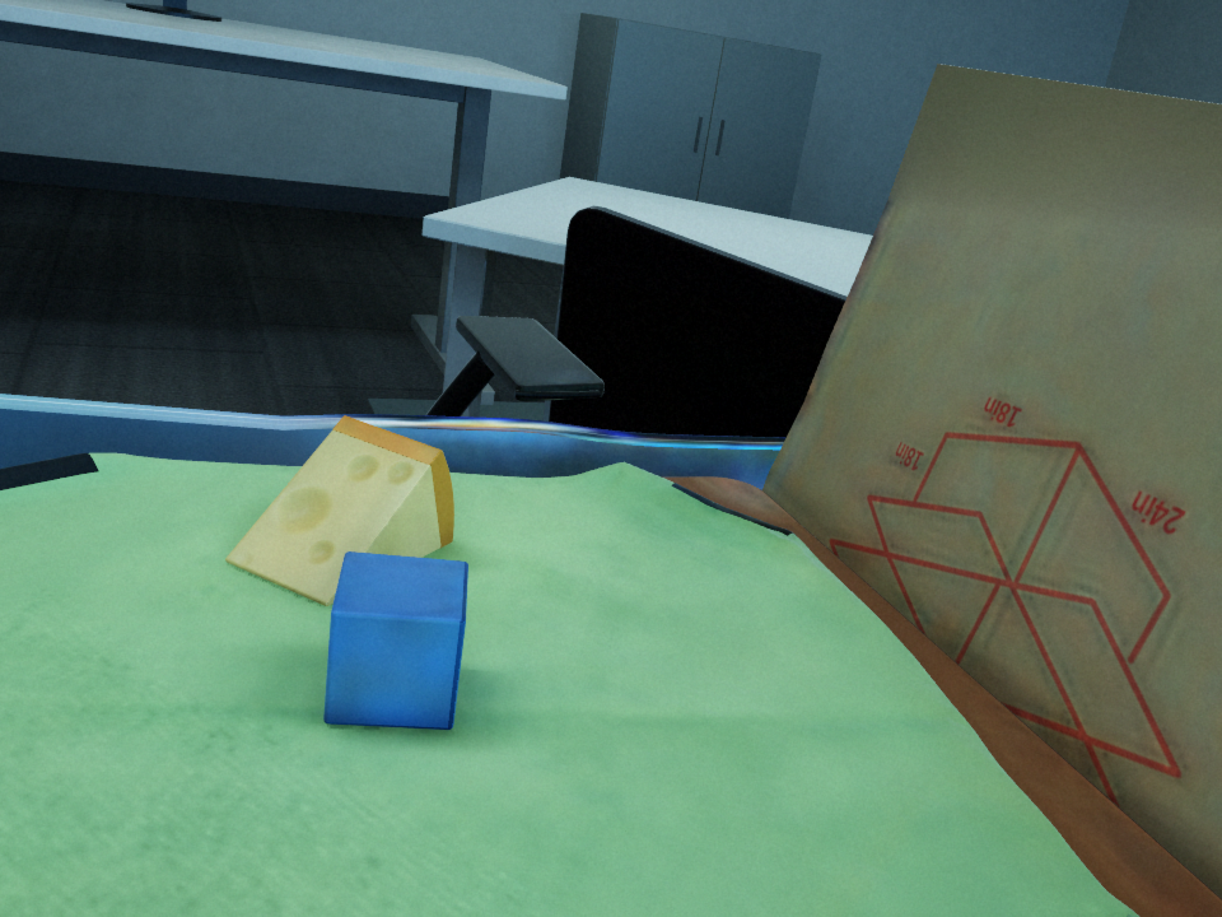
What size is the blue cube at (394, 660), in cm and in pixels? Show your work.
True size ≈ 3.9 cm
Edge pixels: (390, 727), (402, 556)
Apparent size = √((402 - 390)² + (727 - 556)²) = 171 px
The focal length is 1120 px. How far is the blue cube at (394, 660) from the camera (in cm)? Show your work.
Depth = focal length × true size / apparent size = 1120 × 3.9 / 171 = 25.5 cm
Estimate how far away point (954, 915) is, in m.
0.224
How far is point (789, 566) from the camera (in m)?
0.362
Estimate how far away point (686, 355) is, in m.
1.103
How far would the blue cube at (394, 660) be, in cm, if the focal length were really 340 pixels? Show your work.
Depth = focal length × true size / apparent size = 340 × 3.9 / 171 = 7.8 cm
